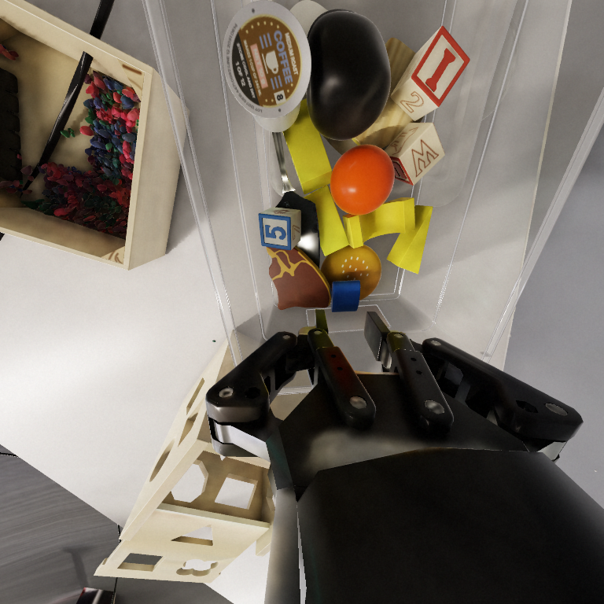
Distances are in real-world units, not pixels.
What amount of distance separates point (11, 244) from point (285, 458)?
327mm

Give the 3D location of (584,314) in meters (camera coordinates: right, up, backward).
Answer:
(0.315, -0.014, -0.235)

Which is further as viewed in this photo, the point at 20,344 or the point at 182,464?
the point at 20,344

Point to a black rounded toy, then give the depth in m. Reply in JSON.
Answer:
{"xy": [352, 108], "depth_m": 0.140}

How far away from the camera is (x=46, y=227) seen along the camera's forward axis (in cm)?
17.0

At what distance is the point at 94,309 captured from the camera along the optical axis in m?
0.239

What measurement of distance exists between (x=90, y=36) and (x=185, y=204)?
10.4cm

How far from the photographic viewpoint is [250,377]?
87 mm

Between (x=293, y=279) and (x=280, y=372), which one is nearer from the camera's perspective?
(x=280, y=372)

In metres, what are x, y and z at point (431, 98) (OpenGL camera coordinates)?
(0.091, 0.143, -0.149)

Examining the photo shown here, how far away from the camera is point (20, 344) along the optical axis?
244mm

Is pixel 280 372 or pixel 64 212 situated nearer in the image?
pixel 280 372

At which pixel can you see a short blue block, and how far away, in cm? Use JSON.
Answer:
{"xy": [345, 295], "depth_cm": 22.2}

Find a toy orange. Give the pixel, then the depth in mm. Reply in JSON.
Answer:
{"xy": [355, 176], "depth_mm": 161}

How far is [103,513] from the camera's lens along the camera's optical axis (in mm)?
389

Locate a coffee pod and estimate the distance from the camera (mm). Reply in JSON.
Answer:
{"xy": [267, 39], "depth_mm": 118}

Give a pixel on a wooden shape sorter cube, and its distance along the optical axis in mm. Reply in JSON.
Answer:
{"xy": [167, 514], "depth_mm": 190}

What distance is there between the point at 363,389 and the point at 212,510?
0.260 m

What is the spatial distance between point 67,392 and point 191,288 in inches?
8.97

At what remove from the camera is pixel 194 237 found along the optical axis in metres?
0.221

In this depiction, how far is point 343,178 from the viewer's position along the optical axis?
0.166 metres

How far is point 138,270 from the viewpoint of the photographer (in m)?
0.228
